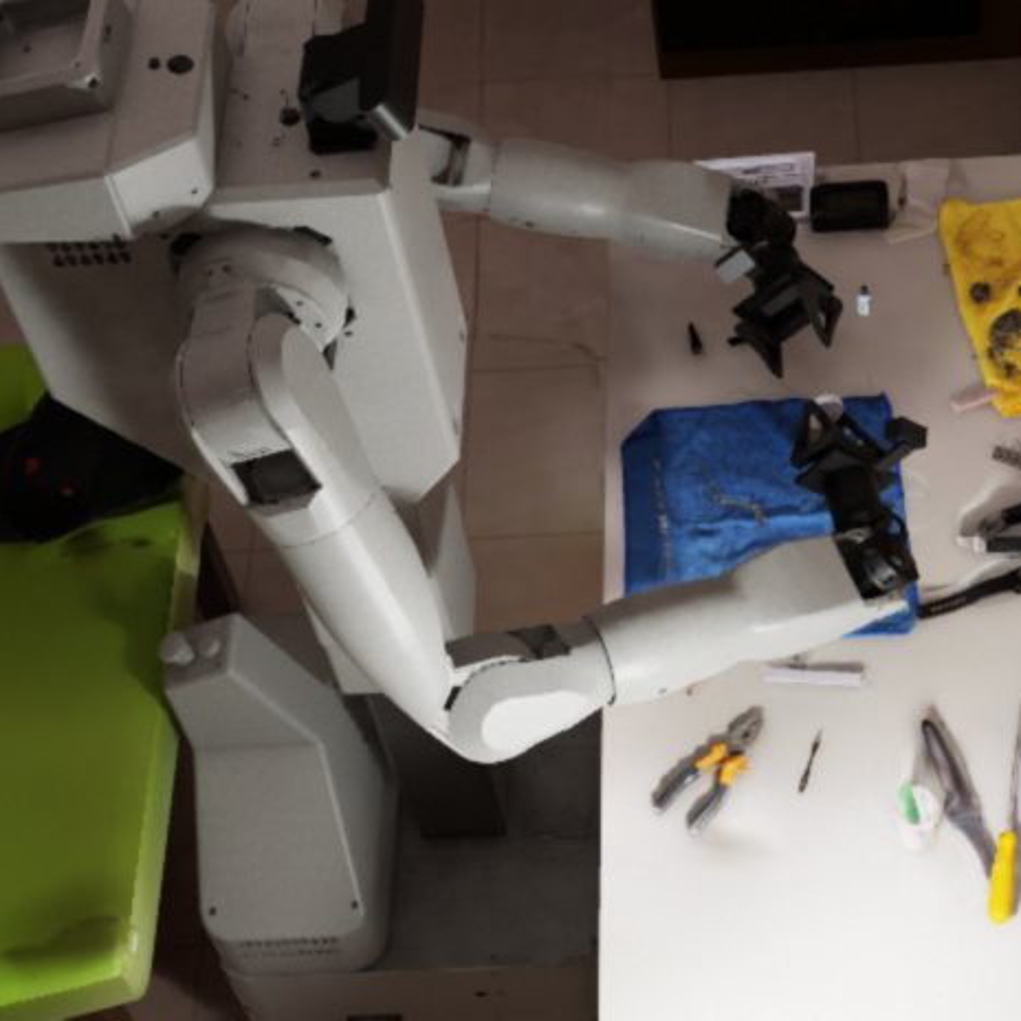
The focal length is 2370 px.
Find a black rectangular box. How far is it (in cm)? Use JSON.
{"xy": [854, 196], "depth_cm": 296.5}
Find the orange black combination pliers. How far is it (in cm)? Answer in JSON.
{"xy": [740, 747], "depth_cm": 251.9}
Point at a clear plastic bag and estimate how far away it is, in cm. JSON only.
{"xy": [914, 201], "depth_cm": 298.6}
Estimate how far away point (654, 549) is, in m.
2.691
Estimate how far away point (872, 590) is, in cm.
246.9
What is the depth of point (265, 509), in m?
2.137
